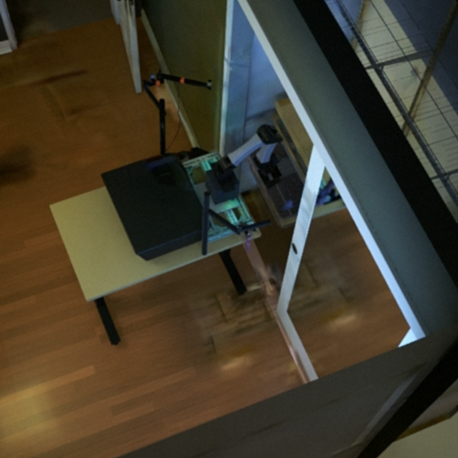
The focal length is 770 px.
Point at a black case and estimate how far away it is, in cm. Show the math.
Position in the image: (148, 187)
Endpoints: (138, 160), (177, 249)
Size in the image = √((177 − 138)² + (249 − 160)²) = 97 px
Actual size ≈ 54.5 cm
Depth = focal length × actual size ÷ size in the image = 770 × 54.5 ÷ 97 = 432.6 cm
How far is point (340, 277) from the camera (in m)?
3.53
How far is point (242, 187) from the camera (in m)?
5.27
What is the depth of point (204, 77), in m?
4.64
